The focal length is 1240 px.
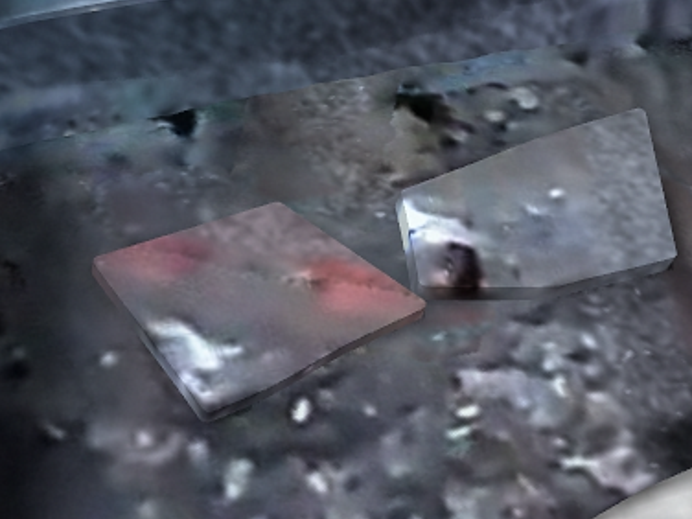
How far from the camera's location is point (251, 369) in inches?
20.59

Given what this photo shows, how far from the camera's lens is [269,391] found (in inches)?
20.47

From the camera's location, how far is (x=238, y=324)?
1.765 ft

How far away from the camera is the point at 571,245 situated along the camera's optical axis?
586 millimetres

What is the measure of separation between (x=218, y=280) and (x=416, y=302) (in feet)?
0.294

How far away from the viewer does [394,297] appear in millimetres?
558

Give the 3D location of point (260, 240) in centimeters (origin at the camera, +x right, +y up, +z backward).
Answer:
(-4.0, 0.9, -57.3)

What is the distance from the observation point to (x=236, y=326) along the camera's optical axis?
537 mm

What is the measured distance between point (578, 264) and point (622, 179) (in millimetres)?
66

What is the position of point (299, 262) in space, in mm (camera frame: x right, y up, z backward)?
(-22, -1, -566)

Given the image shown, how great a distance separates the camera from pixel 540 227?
0.593 meters

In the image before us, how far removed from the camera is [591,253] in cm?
58.5

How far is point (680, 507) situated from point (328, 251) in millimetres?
367

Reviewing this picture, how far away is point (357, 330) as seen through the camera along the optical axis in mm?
543

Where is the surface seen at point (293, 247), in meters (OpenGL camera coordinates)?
(-0.024, 0.006, -0.572)
